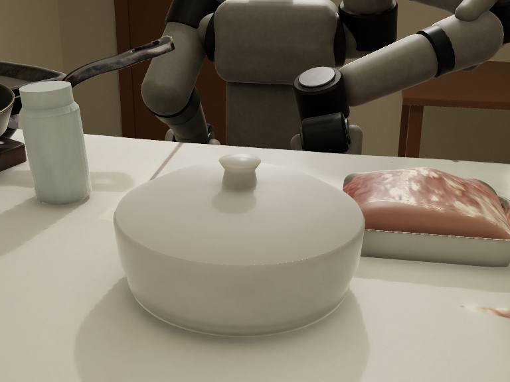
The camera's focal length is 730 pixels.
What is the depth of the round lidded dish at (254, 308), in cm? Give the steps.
Actual span ≈ 14.2 cm
Opposite edges: (124, 272), (352, 276)
Span in the image = sqrt((352 - 124)^2 + (276 - 272)^2) = 228 px
Depth = focal length * actual span / span in the image = 730 * 14.2 / 228 = 45.5 cm
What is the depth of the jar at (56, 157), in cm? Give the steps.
Actual span ≈ 8.1 cm
Opposite edges: (49, 112), (64, 204)
Span in the image = sqrt((64 - 49)^2 + (204 - 112)^2) = 93 px
Depth = focal length * actual span / span in the image = 730 * 8.1 / 93 = 63.6 cm
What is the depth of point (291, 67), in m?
1.179
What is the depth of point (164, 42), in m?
0.737
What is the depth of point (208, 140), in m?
1.469
